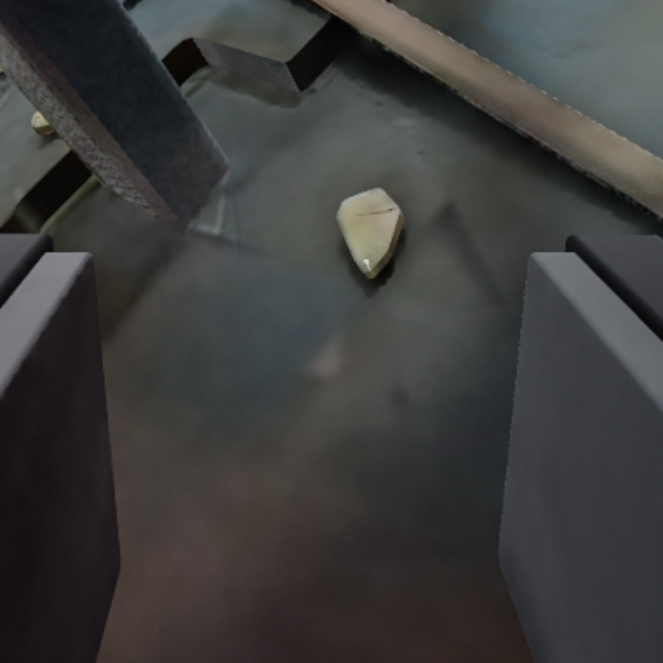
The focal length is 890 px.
Say the depth of the grey steel post.
=> 23.1cm
Where along the depth axis is the cream angular chip, counting from the camera?
=> 23.4cm
Width of the cream angular chip please.
=> 1.6cm
